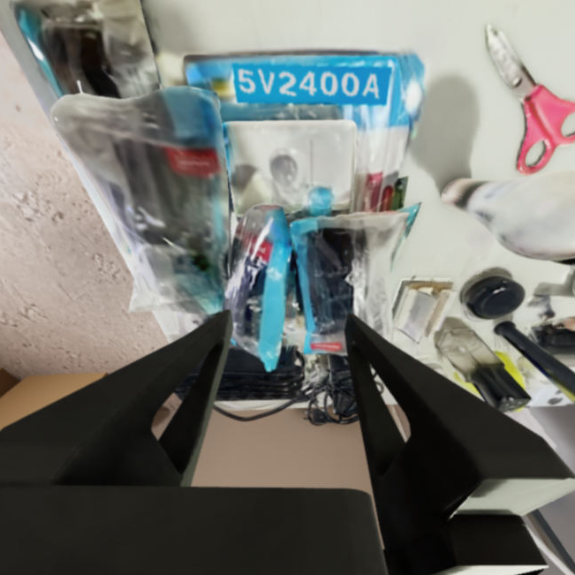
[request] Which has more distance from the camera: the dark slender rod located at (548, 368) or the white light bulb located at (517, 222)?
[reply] The dark slender rod
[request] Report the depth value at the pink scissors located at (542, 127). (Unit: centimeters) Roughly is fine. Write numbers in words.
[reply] Fifteen centimetres
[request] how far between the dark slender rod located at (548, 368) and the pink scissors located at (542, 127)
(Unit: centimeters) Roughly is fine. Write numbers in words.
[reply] Twenty-five centimetres
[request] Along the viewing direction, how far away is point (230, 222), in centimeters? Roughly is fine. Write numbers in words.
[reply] Twenty-one centimetres
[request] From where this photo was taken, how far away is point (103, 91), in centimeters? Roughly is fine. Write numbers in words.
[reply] Thirteen centimetres
